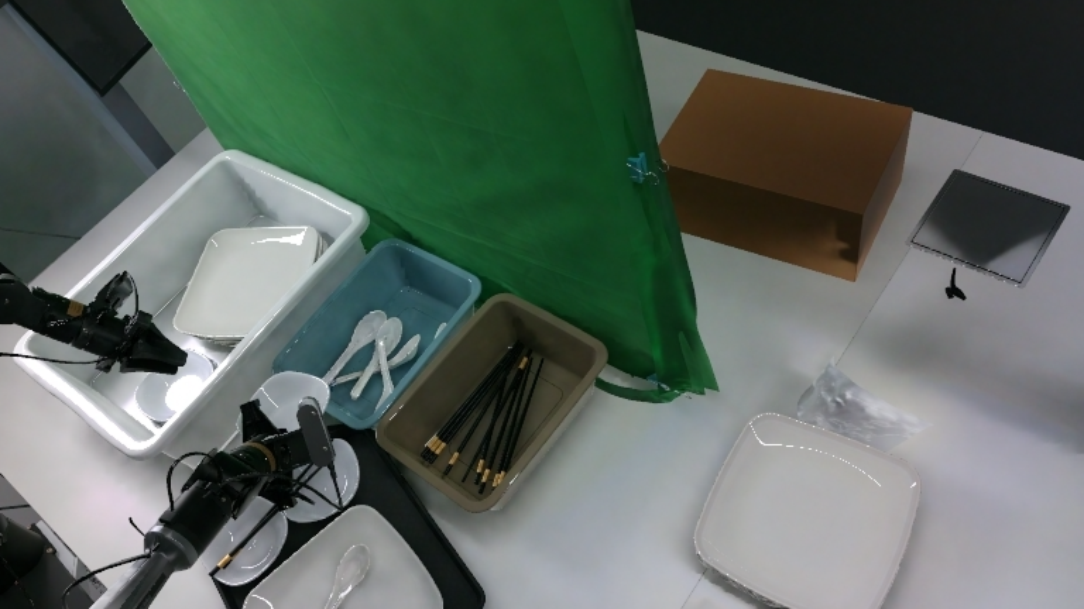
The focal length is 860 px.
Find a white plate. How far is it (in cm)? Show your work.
Location: (833, 530)
Edges: (775, 602), (841, 435)
Size in the image = sqrt((841 - 775)^2 + (602 - 435)^2) = 180 px
Physical size ≈ 23.8 cm
Depth = focal length * physical size / size in the image = 860 * 23.8 / 180 = 113.7 cm
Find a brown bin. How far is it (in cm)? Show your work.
Location: (494, 331)
Edges: (427, 482), (558, 317)
Size in the image = sqrt((558 - 427)^2 + (482 - 317)^2) = 211 px
Physical size ≈ 30.7 cm
Depth = focal length * physical size / size in the image = 860 * 30.7 / 211 = 125.1 cm
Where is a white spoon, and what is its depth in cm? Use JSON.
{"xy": [354, 568], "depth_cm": 120.7}
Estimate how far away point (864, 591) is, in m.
1.03
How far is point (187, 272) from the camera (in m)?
1.62
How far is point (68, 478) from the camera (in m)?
1.43
